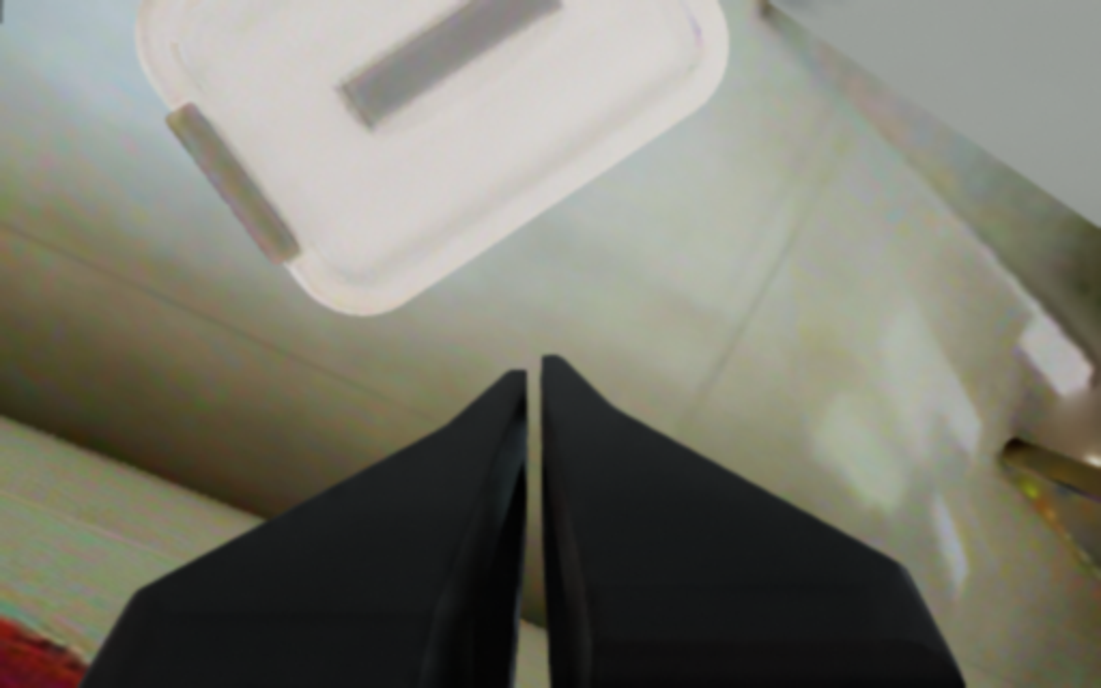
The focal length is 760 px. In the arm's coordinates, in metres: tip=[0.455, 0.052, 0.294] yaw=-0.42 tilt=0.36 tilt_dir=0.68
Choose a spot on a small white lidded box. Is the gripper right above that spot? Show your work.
Small white lidded box: at (233, 173)
Where the gripper would land: (449, 245)
Error right in the picture ~ -0.109 m
Error up in the picture ~ 0.039 m
Picture right, in the arm's axes = (cos(yaw), sin(yaw)) = (cos(-0.42), sin(-0.42)) = (0.913, -0.408)
Picture up, in the arm's axes = (-sin(yaw), cos(yaw)) = (0.408, 0.913)
Move = error right * picture right + error up * picture up = -0.109 * (0.913, -0.408) + 0.039 * (0.408, 0.913) = (-0.084, 0.080) m
Target = tip + move = (0.455, 0.052) + (-0.084, 0.080) = (0.371, 0.132) m
Distance to move = sqrt((-0.084)**2 + 0.080**2) = 0.116 m
Lined up (within 0.02 m)? 0.116 >= 0.02, so no
